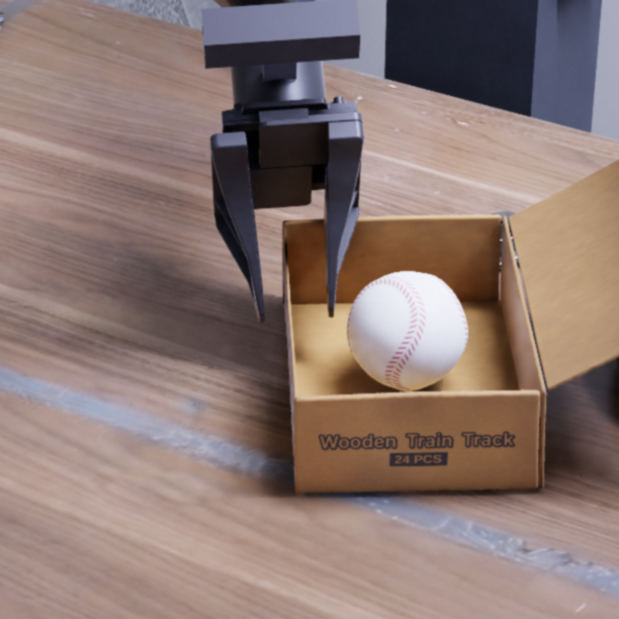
The nearer to the camera, of pixel x=575, y=32 and pixel x=302, y=244, is pixel x=302, y=244.
Checking the white baseball at x=393, y=326 against pixel x=368, y=150, the one with less depth is the white baseball at x=393, y=326.
In camera coordinates, pixel x=163, y=413 has a depth of 1.38 m.
The distance from the camera to pixel x=502, y=453 is 1.31 m.
Looking through the camera, pixel x=35, y=586 is about 1.25 m away.
Pixel x=200, y=428 lies at roughly 1.37 m from the camera.
